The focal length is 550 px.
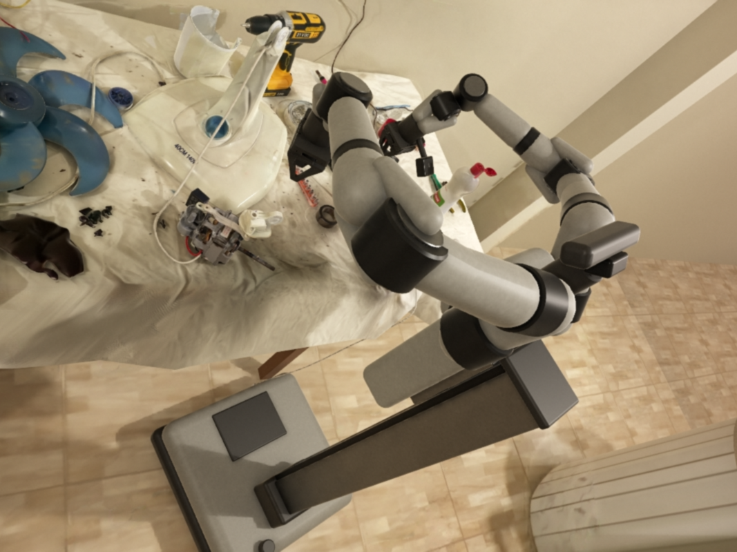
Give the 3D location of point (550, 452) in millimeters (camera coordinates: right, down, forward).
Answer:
(851, 831, 2617)

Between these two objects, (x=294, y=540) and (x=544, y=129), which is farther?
(x=544, y=129)

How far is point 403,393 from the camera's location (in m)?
1.039

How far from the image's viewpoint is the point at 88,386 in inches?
65.56

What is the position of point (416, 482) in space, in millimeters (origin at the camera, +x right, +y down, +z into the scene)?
(186, 800, 2142)

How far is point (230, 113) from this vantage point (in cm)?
111.0

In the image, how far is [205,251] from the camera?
1004mm

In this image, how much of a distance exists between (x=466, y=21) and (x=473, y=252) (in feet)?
3.959

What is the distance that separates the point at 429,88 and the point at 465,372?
3.789 feet

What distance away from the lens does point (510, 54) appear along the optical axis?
5.779ft

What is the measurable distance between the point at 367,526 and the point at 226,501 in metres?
0.617

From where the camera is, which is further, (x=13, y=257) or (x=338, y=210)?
(x=13, y=257)

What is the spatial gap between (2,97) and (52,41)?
241 millimetres

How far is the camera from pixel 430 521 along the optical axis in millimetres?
2093

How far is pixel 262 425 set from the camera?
1700 millimetres

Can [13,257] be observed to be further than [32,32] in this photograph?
No

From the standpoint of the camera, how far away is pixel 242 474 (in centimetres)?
160.5
